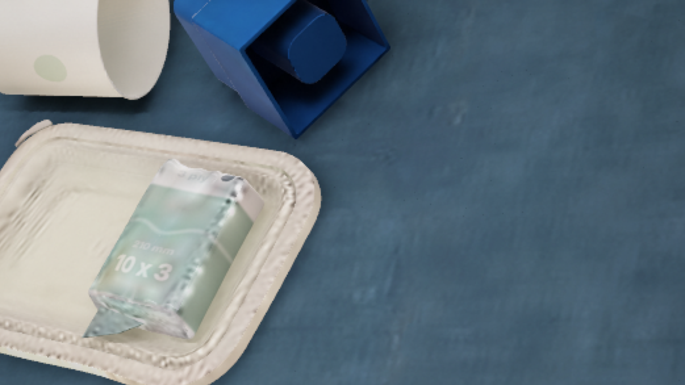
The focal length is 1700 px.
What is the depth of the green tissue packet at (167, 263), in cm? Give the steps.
Actual size ≈ 8.0 cm
Edges: (133, 328), (217, 171)
Apparent size = √((217 − 133)² + (328 − 171)²) = 178 px
Distance from the camera = focal length × actual size / apparent size = 1700 × 8.0 / 178 = 76.4 cm
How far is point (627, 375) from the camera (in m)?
0.625
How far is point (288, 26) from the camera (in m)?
0.743
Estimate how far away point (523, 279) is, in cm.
66.9
